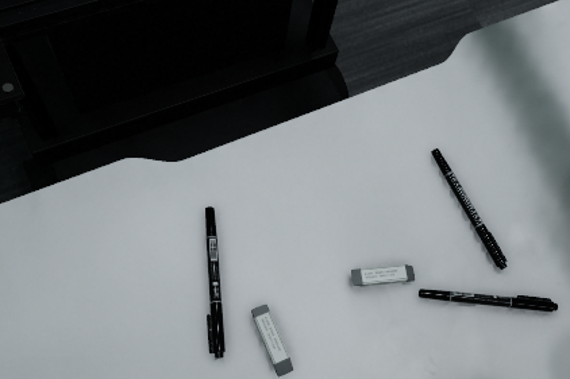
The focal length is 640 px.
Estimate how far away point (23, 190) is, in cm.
132.3
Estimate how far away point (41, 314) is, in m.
0.557
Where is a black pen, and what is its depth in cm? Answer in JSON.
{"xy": [211, 255], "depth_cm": 58.9}
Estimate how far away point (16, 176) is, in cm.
132.9
